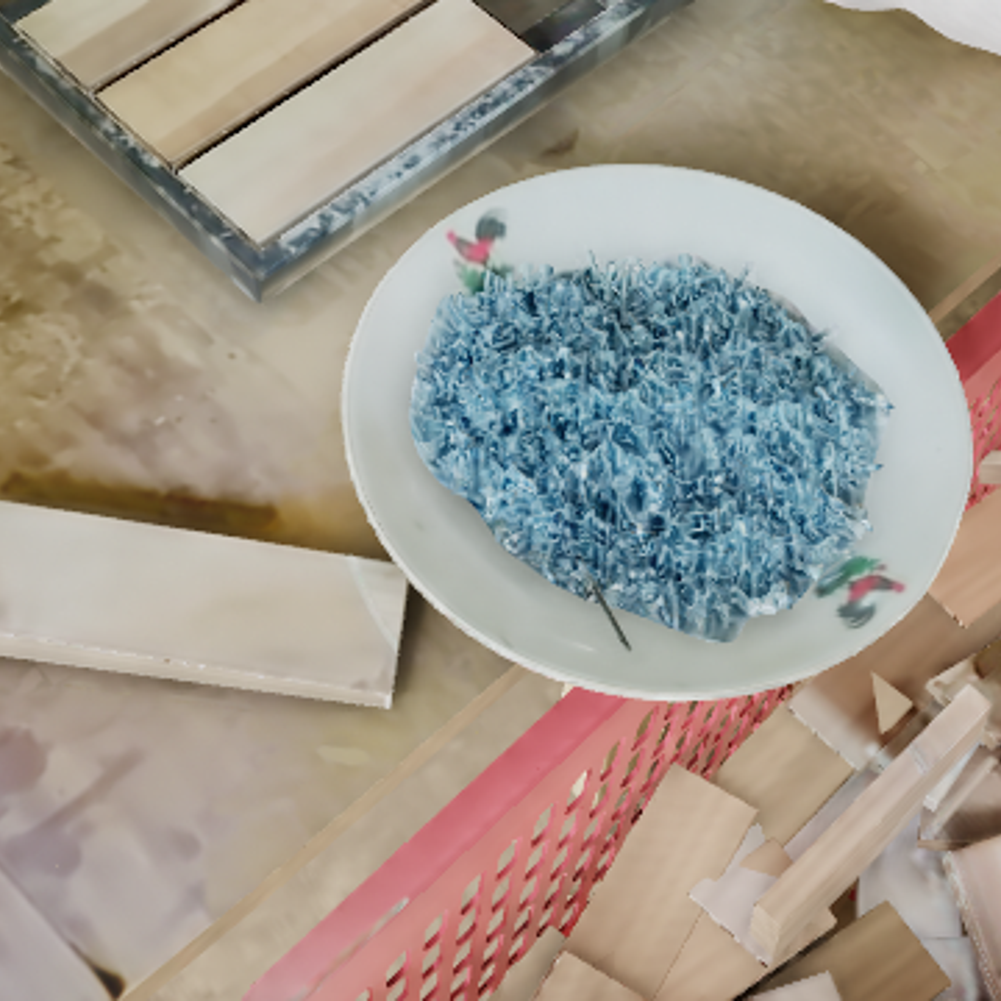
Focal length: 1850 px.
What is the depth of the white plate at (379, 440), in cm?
64.0
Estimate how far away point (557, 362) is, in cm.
65.6
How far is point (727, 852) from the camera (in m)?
0.816
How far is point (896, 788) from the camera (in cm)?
80.5
